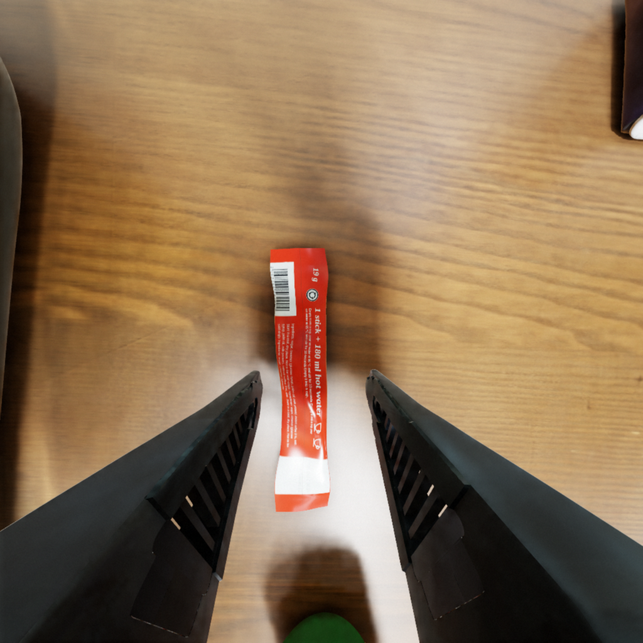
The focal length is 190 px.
Check: the red stick sachet at <306, 471> nearer than 0.08 m to camera?
Answer:
no
What distance is the spot at pixel <282, 265> from the camera at, in metres?
Answer:
0.111 m
Is the separation between the spot at pixel <243, 278> and the camera under 0.2 m?
Answer:
yes
How far back from the lens is the spot at pixel <551, 226>, in metres?
Answer:
0.122 m
Find the depth of the spot at pixel <401, 319>. (in metres)
Answer:
0.121 m
Tell me the distance from the camera to the spot at pixel <132, 304>. (in metres)
Answer:
0.115 m
I'd like the distance from the camera to the spot at pixel <176, 97>. (in metres)
Answer:
0.113 m
Work out how far the spot at pixel <265, 212> is from the camera's viewpoint. (in metres)
Answer:
0.116 m
